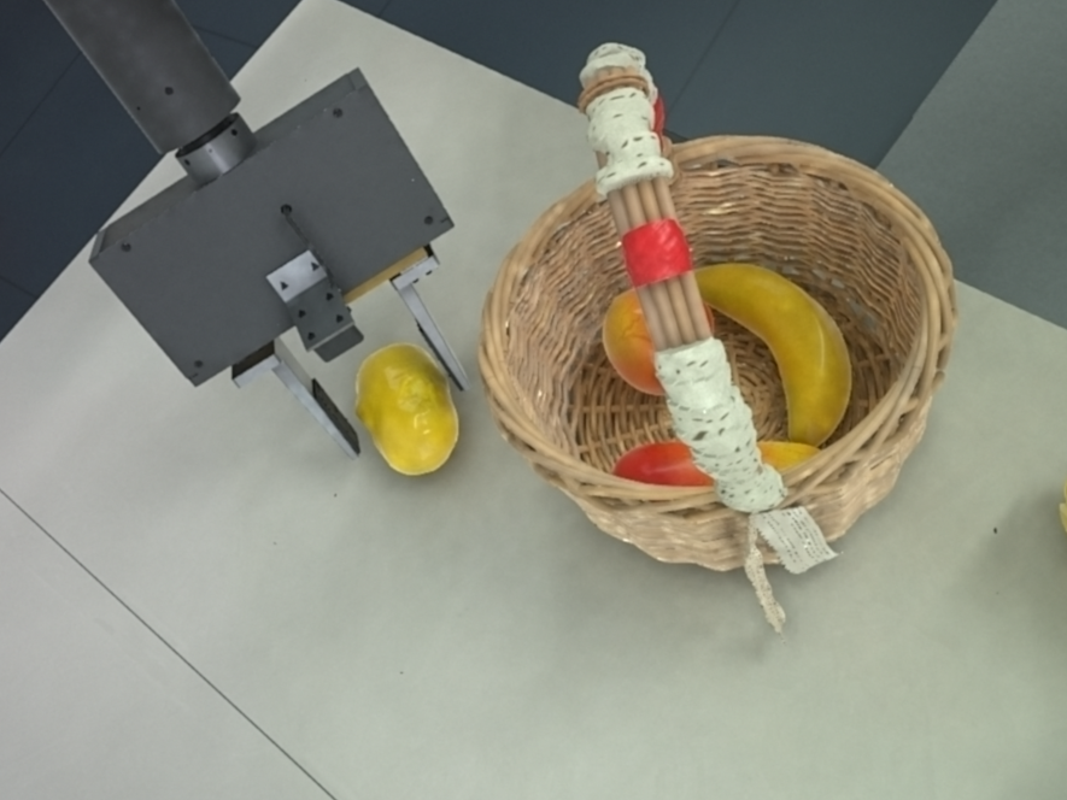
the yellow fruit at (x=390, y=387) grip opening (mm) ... 51
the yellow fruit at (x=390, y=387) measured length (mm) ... 74
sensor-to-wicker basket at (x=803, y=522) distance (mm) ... 446
